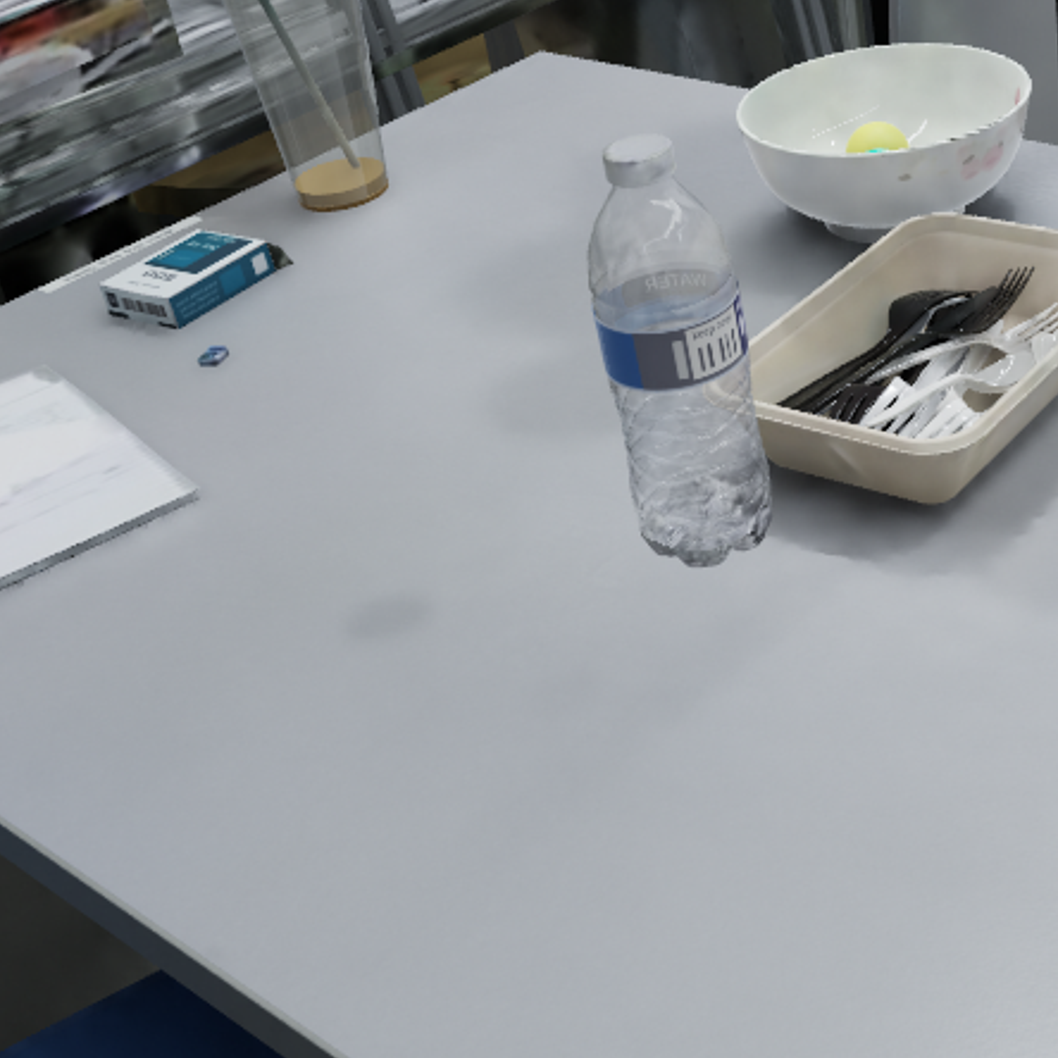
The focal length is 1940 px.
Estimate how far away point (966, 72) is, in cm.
121.2
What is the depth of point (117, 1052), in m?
1.085
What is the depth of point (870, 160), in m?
1.084
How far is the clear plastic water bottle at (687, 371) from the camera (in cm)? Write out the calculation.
True size ≈ 6.2 cm
Opposite edges: (610, 387), (750, 359)
Size in the image = sqrt((750 - 610)^2 + (387 - 359)^2) = 143 px
Distance from the camera = focal length * true size / size in the image = 1940 * 6.2 / 143 = 84.1 cm
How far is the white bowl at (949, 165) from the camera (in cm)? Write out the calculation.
True size ≈ 17.0 cm
Opposite edges: (762, 178), (1031, 88)
Size in the image = sqrt((1031 - 762)^2 + (178 - 88)^2) = 284 px
Distance from the camera = focal length * true size / size in the image = 1940 * 17.0 / 284 = 116.1 cm
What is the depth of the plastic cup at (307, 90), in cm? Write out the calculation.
True size ≈ 7.2 cm
Opposite edges: (262, 101), (371, 77)
Size in the image = sqrt((371 - 262)^2 + (101 - 77)^2) = 112 px
Distance from the camera = focal length * true size / size in the image = 1940 * 7.2 / 112 = 124.7 cm
